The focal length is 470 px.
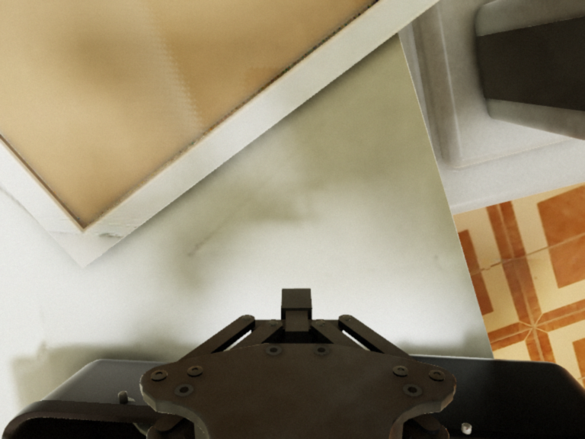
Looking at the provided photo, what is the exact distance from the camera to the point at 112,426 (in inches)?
14.55

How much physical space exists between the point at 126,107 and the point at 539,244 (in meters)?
1.132

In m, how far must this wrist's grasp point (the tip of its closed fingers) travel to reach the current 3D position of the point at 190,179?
0.136

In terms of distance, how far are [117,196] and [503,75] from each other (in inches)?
21.38

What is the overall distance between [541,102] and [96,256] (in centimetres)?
51.1

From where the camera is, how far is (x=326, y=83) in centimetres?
28.8

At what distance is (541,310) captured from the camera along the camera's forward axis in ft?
3.995

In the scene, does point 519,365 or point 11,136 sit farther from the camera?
point 519,365

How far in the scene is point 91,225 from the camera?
0.315m

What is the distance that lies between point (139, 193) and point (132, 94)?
62 millimetres

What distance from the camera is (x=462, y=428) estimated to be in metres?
0.258

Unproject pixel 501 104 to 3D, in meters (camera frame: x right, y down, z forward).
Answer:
(0.298, -0.165, 0.671)

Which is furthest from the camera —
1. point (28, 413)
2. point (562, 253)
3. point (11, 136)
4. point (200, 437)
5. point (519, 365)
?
point (562, 253)

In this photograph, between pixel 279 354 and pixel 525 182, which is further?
pixel 525 182

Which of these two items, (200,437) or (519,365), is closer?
(200,437)

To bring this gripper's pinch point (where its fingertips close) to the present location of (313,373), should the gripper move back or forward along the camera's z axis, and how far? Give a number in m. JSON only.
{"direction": "back", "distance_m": 0.067}

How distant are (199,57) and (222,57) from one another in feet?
0.046

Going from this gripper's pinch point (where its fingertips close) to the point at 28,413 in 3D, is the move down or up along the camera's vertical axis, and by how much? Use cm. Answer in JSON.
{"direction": "down", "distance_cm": 7.9}

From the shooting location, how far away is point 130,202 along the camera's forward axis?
310 millimetres

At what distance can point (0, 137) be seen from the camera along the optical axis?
29.8 centimetres

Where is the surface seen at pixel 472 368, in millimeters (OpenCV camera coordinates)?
(125, 103, 327)

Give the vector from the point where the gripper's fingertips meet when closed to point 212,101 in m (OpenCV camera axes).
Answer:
(-0.051, -0.109, 0.091)

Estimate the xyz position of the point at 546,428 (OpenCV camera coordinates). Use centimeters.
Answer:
(14.4, 11.9, 26.7)

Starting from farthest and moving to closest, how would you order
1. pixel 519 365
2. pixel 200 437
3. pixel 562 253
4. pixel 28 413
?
pixel 562 253
pixel 519 365
pixel 28 413
pixel 200 437

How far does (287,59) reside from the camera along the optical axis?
28.7cm

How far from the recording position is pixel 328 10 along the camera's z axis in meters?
0.279

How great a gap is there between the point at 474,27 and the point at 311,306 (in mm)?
656
